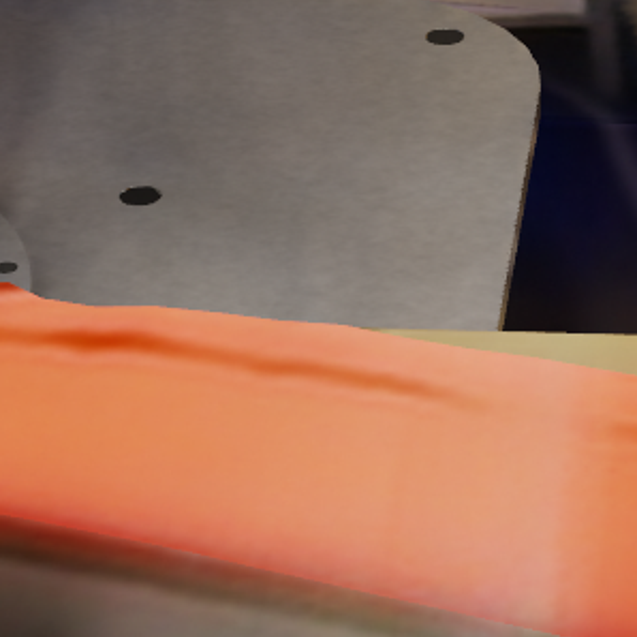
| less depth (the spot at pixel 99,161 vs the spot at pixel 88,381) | spot at pixel 88,381 |
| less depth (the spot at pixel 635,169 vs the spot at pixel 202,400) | spot at pixel 202,400 |
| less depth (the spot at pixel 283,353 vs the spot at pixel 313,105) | spot at pixel 283,353 |
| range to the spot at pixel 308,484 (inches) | 15.4 |
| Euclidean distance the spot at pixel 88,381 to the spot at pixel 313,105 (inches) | 24.2 |
